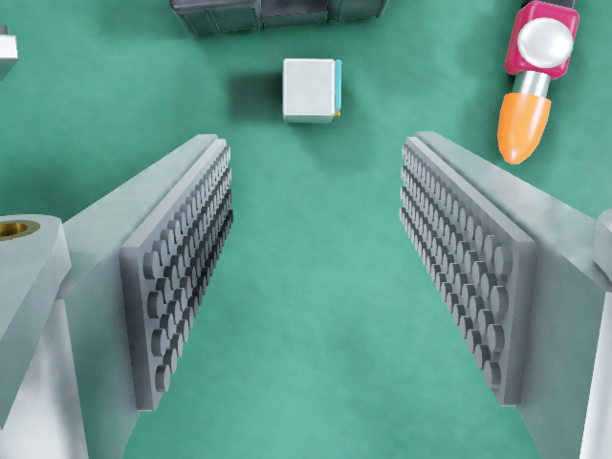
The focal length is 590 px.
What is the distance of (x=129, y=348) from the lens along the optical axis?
6.5 cm

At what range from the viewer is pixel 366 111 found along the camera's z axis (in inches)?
7.11

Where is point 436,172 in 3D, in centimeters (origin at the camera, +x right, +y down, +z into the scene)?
(2.2, -1.0, 10.0)

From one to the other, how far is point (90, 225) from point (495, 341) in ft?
0.16

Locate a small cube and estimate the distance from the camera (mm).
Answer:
(320,89), 163 mm

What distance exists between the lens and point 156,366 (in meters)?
0.07

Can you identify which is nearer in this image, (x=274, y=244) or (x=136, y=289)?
(x=136, y=289)

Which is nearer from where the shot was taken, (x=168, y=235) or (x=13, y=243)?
(x=13, y=243)

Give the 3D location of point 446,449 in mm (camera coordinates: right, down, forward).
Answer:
(45, 70, 187)

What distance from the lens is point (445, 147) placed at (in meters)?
0.11

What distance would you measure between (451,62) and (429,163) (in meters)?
0.09

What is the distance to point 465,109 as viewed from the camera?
181 mm

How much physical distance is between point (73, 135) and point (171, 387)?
84 millimetres

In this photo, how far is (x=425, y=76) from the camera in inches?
7.09

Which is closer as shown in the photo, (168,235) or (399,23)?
(168,235)

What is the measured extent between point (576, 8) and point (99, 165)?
0.505 feet

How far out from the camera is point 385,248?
18.3 cm

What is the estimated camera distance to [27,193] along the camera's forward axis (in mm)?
181
